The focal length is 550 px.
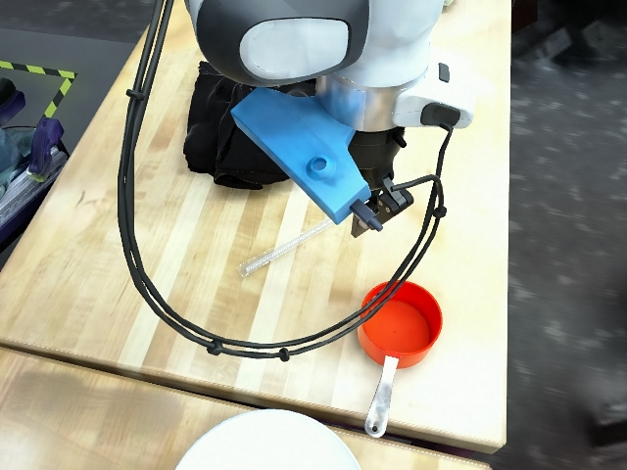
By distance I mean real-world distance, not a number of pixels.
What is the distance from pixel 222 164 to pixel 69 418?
333 mm

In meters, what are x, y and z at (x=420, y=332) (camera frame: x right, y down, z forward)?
(0.122, 0.111, 0.626)

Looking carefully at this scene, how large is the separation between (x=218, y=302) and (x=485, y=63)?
1.909 feet

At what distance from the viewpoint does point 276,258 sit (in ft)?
2.23

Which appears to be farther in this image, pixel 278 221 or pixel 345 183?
pixel 278 221

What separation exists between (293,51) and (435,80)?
0.453ft

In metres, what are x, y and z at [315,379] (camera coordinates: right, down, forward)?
(0.003, 0.156, 0.596)

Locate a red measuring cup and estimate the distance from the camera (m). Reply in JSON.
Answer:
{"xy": [401, 341], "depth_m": 0.619}

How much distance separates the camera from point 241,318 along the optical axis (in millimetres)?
633

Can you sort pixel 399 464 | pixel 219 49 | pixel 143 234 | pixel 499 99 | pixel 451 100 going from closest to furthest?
1. pixel 219 49
2. pixel 451 100
3. pixel 399 464
4. pixel 143 234
5. pixel 499 99

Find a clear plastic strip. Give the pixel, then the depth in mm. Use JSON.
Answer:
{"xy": [263, 259], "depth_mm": 667}

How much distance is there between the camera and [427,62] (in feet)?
1.36

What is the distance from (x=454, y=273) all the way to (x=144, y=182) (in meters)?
0.42

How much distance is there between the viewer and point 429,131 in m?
0.80

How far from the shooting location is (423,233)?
47.2 centimetres

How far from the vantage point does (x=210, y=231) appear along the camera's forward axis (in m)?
0.70

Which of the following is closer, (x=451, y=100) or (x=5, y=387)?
(x=451, y=100)

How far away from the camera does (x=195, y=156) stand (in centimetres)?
72.7

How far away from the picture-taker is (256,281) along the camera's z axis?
660mm
